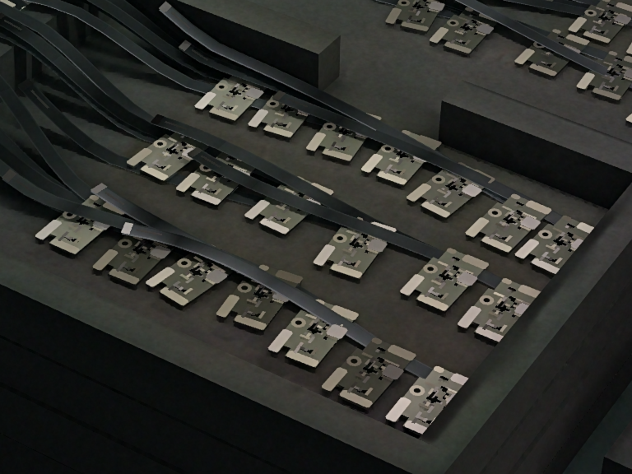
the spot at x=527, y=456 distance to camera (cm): 79.4
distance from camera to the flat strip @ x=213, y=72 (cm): 92.7
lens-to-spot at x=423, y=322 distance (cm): 80.3
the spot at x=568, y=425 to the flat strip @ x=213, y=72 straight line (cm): 23.5
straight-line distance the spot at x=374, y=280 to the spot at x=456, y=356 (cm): 5.4
